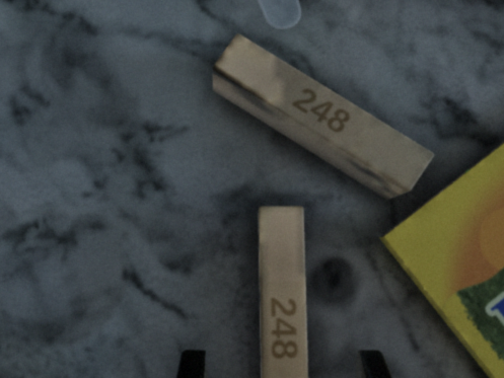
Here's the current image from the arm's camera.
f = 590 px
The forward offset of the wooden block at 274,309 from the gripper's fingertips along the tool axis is 0.014 meters.
